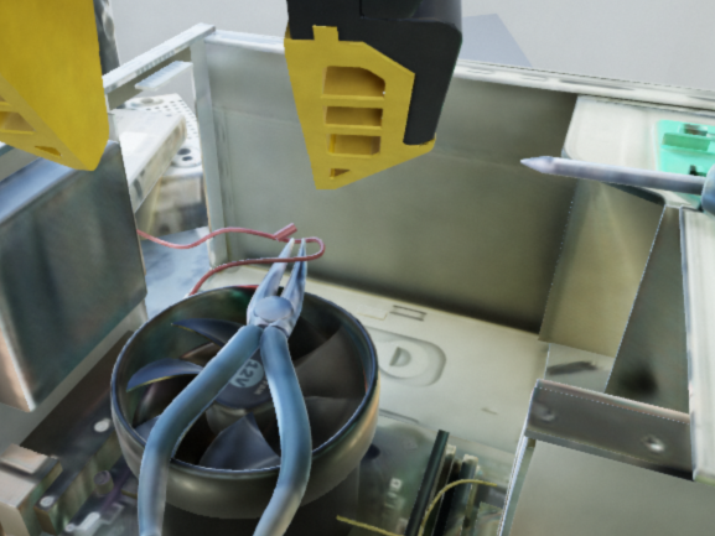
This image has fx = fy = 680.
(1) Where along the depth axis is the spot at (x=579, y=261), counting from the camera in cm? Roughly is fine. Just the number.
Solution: 36
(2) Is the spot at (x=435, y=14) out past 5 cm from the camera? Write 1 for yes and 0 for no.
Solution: 1
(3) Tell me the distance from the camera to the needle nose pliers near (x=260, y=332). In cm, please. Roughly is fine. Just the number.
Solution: 26
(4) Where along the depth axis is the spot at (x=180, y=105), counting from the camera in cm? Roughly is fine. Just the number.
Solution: 59
